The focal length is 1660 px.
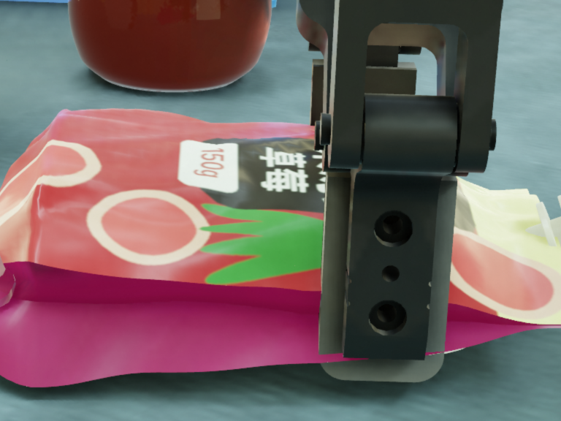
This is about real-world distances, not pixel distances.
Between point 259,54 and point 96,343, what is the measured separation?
22.1 centimetres

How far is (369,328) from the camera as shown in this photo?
28.2cm

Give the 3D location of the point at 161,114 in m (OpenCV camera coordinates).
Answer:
(-0.026, -0.021, 0.360)

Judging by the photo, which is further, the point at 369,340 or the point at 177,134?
the point at 177,134

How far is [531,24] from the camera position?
0.598m

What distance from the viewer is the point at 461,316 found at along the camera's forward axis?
292mm

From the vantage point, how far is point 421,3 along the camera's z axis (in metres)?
0.244

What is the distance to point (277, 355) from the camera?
0.291m

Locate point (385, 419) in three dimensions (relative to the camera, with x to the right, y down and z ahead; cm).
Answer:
(1.8, 3.7, 29.0)

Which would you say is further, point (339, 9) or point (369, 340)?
point (369, 340)

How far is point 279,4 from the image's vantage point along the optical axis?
61.4 centimetres

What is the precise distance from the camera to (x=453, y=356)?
317mm

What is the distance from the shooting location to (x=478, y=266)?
0.993 ft

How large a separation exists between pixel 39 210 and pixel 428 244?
71 millimetres

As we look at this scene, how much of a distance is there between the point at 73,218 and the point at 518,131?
0.656 ft

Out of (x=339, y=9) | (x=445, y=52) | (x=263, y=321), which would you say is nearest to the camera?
(x=339, y=9)
